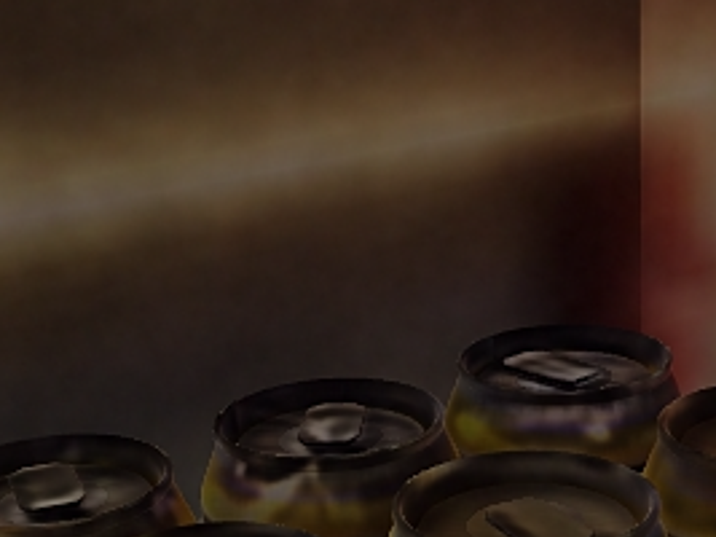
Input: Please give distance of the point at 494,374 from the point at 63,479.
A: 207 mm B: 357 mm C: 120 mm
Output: C
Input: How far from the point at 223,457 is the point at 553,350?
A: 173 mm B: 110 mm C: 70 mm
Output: B
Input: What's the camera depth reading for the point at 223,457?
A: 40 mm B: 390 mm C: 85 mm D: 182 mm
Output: B
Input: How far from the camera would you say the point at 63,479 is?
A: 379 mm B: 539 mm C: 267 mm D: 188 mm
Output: A
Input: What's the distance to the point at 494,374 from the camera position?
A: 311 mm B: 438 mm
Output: B
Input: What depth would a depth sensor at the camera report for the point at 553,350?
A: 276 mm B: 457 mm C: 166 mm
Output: B
